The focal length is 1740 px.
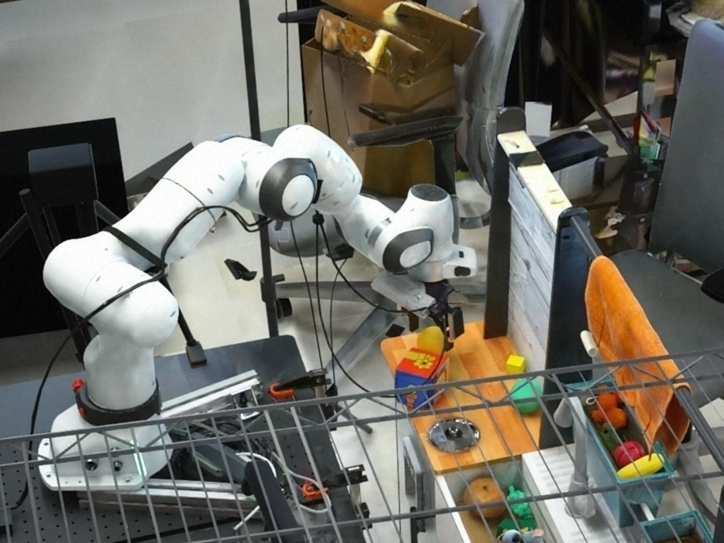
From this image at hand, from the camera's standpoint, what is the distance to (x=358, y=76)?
150.50 inches

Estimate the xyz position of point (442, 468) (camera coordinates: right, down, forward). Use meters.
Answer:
(0.145, 0.355, 3.132)

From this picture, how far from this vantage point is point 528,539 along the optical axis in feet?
10.071

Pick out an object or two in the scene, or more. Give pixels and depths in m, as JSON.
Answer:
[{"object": "orange towel", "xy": [610, 337], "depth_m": 2.749}]

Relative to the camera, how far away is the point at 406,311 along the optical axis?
3.161 m

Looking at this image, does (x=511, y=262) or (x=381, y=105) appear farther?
(x=381, y=105)

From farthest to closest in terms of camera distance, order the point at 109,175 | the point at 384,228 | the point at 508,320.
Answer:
the point at 109,175, the point at 508,320, the point at 384,228

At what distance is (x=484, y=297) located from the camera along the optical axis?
4.314m

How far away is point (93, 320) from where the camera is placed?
268.0 centimetres

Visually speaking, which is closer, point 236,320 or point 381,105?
point 381,105

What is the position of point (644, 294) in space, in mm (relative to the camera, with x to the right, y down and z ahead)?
(601, 49, 3690)

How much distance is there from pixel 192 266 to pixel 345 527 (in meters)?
1.922

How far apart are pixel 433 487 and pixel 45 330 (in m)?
1.535

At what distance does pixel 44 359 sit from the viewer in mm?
4351

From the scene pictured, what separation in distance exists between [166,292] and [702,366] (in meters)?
1.296

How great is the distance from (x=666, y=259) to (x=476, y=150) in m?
0.500

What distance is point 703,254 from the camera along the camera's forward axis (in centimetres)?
372.0

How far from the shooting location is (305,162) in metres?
2.827
